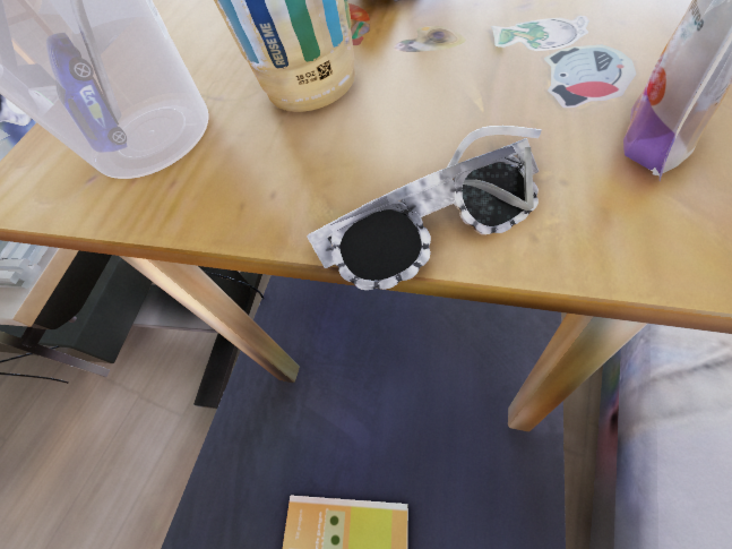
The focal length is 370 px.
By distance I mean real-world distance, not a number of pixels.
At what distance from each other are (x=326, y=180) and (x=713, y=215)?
190 mm

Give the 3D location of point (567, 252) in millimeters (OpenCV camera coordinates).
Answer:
(93, -11, 168)

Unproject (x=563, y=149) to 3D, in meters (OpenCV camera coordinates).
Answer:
(0.109, -0.068, 0.197)

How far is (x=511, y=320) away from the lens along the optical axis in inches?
27.49

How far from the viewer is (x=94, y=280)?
2.197 feet

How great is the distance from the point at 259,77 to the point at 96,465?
1331mm

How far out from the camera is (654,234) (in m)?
0.164

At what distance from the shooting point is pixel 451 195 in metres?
0.173

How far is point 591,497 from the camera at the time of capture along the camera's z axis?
0.875 m

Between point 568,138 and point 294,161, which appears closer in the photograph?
point 568,138

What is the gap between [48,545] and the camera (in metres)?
1.049

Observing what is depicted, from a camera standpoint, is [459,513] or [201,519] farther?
[201,519]

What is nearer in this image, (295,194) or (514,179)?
(514,179)

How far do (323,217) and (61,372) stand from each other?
5.036ft

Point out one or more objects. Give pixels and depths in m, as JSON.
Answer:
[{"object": "pouch", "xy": [672, 135], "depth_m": 0.161}]

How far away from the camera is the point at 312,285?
81.4 centimetres

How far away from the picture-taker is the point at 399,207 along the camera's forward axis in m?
0.171

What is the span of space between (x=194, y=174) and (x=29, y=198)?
12.2cm
